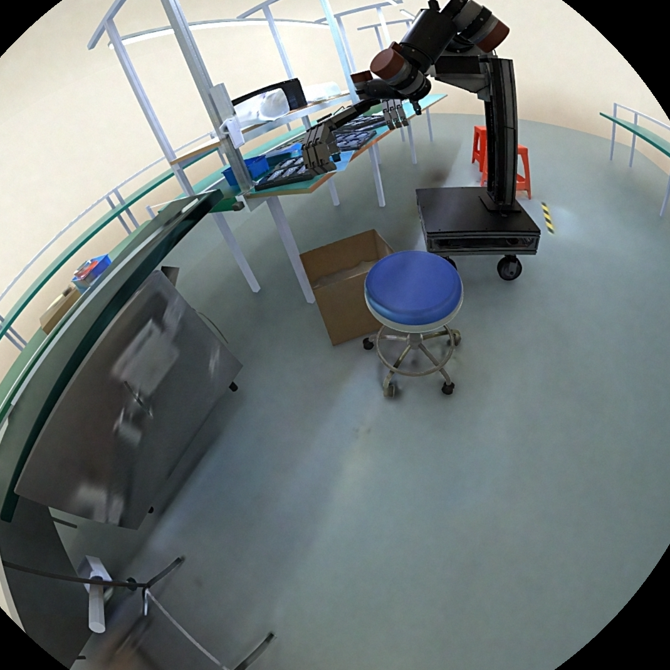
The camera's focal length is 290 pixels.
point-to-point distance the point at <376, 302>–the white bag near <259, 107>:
0.896 m
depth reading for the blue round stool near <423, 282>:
0.857 m
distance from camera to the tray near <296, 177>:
0.885 m
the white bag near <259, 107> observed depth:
0.849 m
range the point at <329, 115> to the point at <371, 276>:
0.556 m
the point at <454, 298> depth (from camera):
0.802 m
